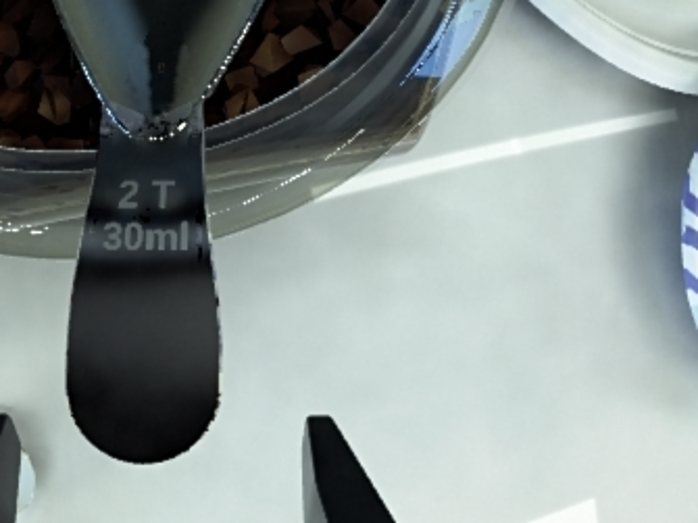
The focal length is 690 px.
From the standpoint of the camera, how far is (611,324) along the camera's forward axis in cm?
26.0

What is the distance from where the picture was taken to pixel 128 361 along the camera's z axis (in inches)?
4.39

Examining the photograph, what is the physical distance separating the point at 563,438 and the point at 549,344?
3.8cm

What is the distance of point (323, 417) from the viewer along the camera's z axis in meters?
0.106

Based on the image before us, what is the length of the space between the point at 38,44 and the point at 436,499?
20.3 centimetres

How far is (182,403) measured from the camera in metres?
0.112

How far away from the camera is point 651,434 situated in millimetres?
264

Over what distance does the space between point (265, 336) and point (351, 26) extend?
0.402 ft

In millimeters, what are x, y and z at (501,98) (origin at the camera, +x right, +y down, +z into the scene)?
(58, -61, 252)

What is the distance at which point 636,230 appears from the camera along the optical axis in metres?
0.262

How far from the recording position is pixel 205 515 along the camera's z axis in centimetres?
23.1

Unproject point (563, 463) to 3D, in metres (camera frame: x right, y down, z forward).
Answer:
(0.087, 0.077, 0.256)

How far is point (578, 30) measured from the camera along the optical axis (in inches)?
9.31

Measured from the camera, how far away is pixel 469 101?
0.818 feet

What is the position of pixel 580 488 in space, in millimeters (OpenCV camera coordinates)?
(96, 88, 258)

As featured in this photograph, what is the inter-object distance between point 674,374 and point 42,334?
0.813 ft

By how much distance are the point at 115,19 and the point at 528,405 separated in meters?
0.198
